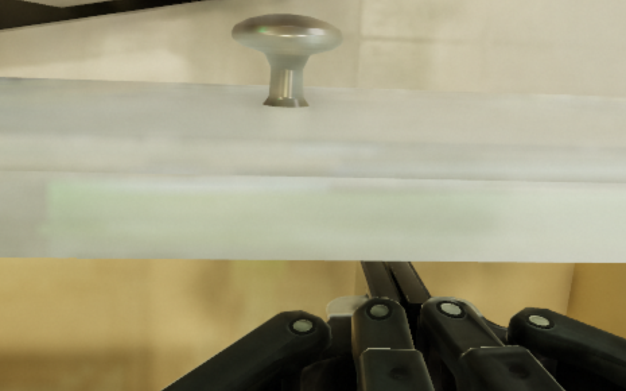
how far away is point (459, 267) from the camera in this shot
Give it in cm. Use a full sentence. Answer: Judging by eye, point (459, 267) is 22.8 centimeters from the camera.
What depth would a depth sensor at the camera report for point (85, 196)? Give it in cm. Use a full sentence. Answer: Point (85, 196) appears at a camera distance of 8.7 centimeters.
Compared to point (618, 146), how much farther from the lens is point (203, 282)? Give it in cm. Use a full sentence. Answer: The difference in camera distance, point (203, 282) minus point (618, 146), is 11.6 centimeters.
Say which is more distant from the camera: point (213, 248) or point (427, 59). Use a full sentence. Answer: Of point (213, 248) and point (427, 59), the more remote from the camera is point (427, 59).
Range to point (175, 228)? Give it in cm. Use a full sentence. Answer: From the viewpoint of this photo, point (175, 228) is 9.0 centimeters away.
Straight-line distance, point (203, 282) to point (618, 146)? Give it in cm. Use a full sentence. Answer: Point (203, 282) and point (618, 146) sit about 16.1 centimeters from each other.
